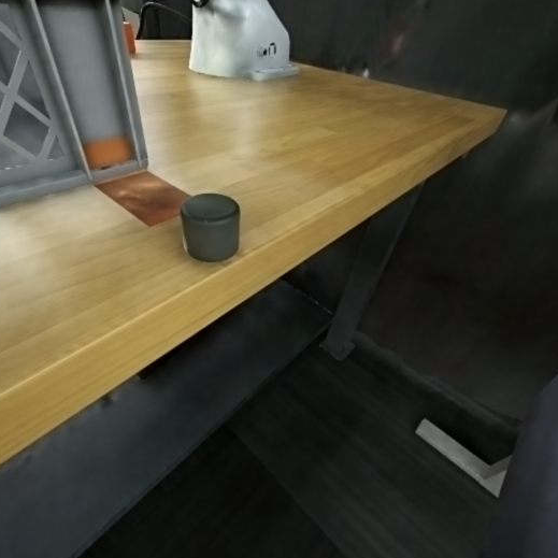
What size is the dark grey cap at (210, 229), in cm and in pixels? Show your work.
True span ≈ 3.6 cm
Edges: (210, 193), (210, 262)
Apparent span = 262 - 193 = 69 px
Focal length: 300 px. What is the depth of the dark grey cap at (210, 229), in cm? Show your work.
Depth = focal length · true span / apparent span = 300 · 3.6 / 69 = 15.7 cm
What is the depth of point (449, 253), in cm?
74.0
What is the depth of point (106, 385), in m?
0.136
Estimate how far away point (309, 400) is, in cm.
90.7
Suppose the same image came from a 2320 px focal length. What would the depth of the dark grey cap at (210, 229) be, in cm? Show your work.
Depth = focal length · true span / apparent span = 2320 · 3.6 / 69 = 121.0 cm
